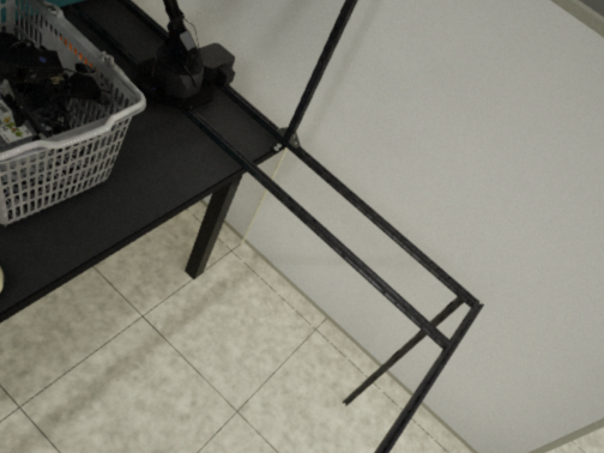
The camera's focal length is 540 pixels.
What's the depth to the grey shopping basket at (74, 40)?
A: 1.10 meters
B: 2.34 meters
A: 1.10 meters
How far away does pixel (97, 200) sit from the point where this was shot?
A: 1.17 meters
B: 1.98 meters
A: 1.17 meters
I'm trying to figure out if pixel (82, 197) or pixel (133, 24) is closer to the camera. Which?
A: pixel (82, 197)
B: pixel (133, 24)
A: pixel (82, 197)
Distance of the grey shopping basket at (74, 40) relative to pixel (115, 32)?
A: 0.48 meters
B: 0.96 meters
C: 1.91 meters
A: 0.48 meters
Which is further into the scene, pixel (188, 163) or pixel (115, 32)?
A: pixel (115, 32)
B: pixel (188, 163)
A: pixel (115, 32)
